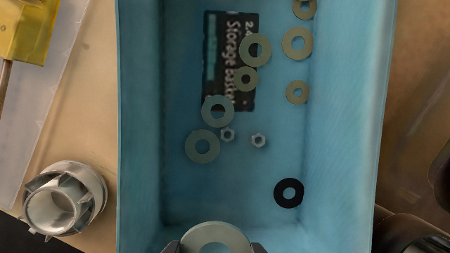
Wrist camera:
Operator: By how much, and which way, is the grey finned cylinder off to the side of the gripper? Tell me briefly.
Robot: Estimate: 11.6 centimetres to the left.
Operator: How far would my fingertips travel in a straight line to get to the beige washer at (266,50)? Tell me briefly.
Robot: Around 14.1 centimetres, I'd say.
Operator: Forward gap along the tool axis between gripper tips and the small olive washer at (249,85)? Tell me briefly.
Robot: 11.8 centimetres or so.
Operator: do i go right to grab the small olive washer at (249,85)?
Robot: yes
Operator: how far to strafe and how far to raise or lower to aim at the grey-green washer at (223,100)
Use a full sentence.
Robot: The move is 0.5 centimetres to the right and 2.8 centimetres up.
Operator: Left or right of the gripper: the black washer at (282,183)? Tell me briefly.
Robot: Pretty sure it's right.
